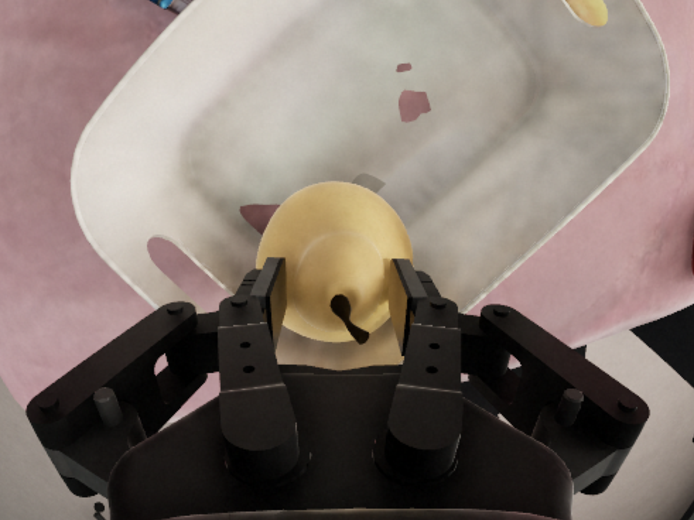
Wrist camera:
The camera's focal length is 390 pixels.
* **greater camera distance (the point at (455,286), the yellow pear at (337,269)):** the point at (455,286)
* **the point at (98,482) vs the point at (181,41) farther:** the point at (181,41)
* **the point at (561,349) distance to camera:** 8.9 centimeters
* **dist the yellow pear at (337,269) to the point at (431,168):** 14.2 centimeters
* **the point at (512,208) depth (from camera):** 17.8 centimeters
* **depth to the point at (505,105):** 22.7 centimeters
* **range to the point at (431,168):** 24.1 centimeters
